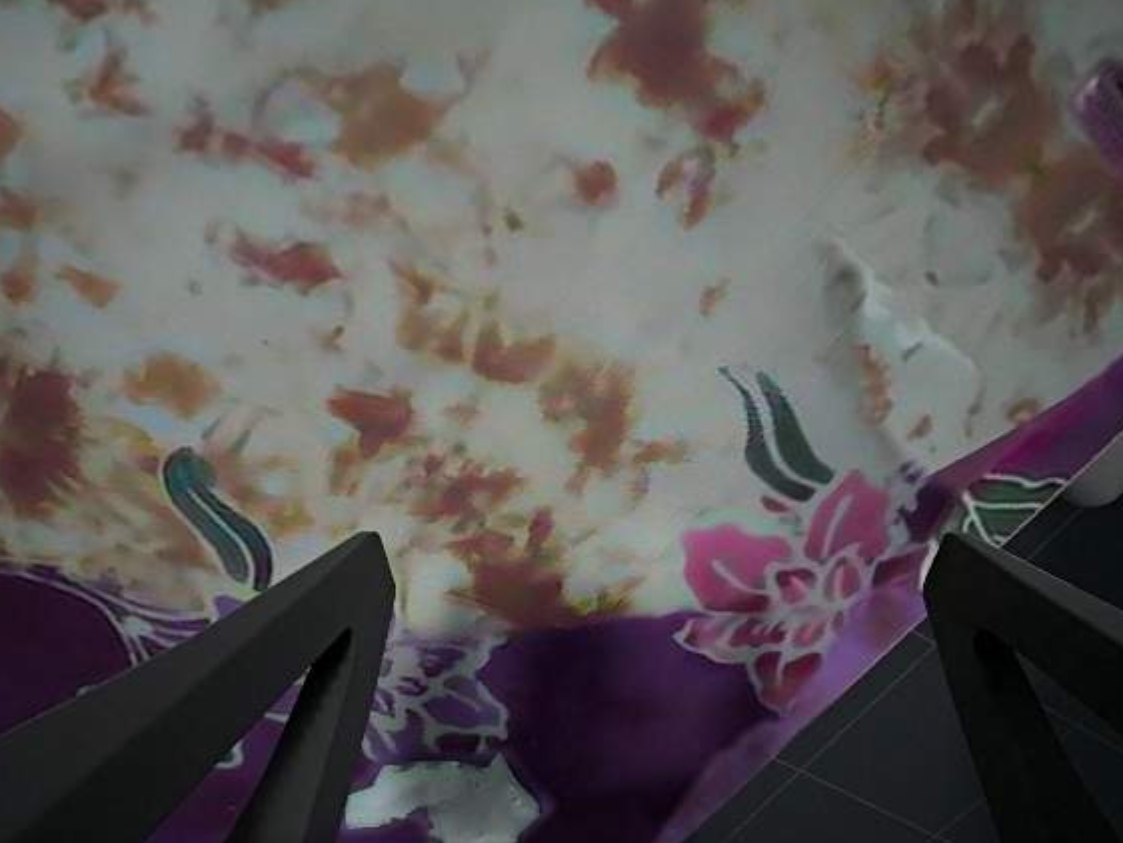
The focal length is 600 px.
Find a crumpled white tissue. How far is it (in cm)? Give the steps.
Pixel: (494, 804)
Opposite edges: (347, 823), (539, 806)
Apparent size = √((539 − 347)² + (823 − 806)²) = 193 px
Physical size ≈ 7.9 cm
Distance from the camera = focal length × physical size / apparent size = 600 × 7.9 / 193 = 24.6 cm
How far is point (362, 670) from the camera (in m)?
0.088
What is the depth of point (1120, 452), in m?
0.781
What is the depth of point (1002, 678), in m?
0.084
